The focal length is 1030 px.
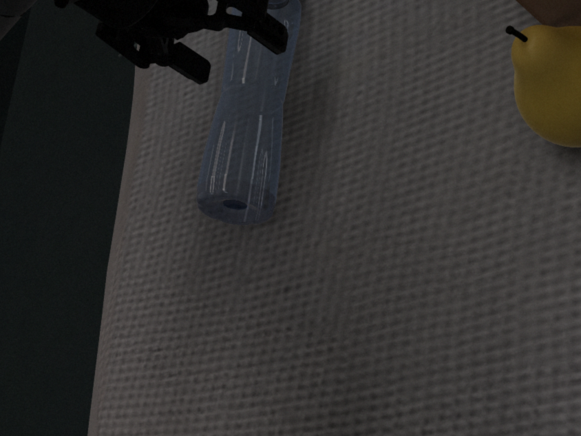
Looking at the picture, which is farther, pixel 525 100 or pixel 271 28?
pixel 271 28

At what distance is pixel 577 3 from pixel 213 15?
10.74 inches

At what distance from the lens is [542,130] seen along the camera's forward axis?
0.631 m

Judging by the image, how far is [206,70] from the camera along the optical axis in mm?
888

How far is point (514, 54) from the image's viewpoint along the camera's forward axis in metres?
0.606

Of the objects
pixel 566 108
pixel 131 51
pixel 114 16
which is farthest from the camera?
pixel 131 51

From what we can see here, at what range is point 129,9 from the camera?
75.7 cm

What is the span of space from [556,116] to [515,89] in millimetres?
35

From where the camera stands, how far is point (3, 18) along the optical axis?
0.632m

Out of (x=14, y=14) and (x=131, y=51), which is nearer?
(x=14, y=14)

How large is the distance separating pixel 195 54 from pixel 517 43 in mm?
354

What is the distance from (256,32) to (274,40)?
0.019m

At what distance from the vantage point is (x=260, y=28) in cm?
80.4

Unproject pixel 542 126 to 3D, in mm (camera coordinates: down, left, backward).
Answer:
(-56, -154, -628)

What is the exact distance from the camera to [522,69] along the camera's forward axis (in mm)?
606

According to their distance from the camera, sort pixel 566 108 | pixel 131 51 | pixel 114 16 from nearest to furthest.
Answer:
pixel 566 108 < pixel 114 16 < pixel 131 51

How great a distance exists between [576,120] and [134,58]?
0.397 meters

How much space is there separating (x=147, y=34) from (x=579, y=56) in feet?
1.163

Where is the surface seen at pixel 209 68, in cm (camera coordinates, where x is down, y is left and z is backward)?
(-12.9, 7.0, -89.2)

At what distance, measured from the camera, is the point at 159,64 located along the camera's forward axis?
0.862 metres

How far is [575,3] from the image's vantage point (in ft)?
2.214

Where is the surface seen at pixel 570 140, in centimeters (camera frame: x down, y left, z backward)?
(-4.8, -17.1, -62.8)
